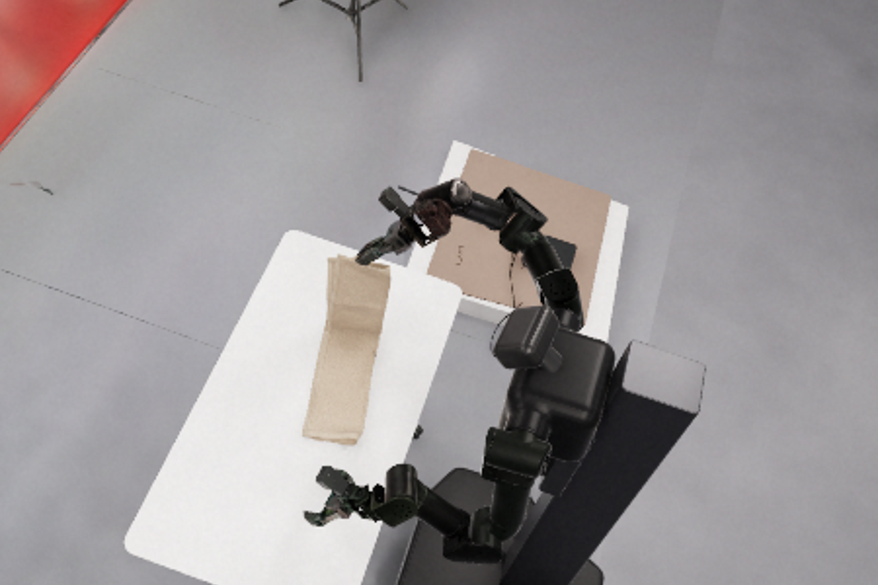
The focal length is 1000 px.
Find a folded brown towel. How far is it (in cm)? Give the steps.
Location: (326, 404)
Edge pixels: (334, 442), (359, 265)
Apparent size = sqrt((359 - 334)^2 + (442 - 265)^2) = 179 px
Actual size: about 49.4 cm
Distance from the camera = focal length * actual size / apparent size = 1000 * 49.4 / 179 = 276.0 cm
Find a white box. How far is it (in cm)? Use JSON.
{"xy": [601, 324], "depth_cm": 405.7}
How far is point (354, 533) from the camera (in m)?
2.626
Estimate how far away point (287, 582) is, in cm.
252.1
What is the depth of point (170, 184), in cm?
432.2
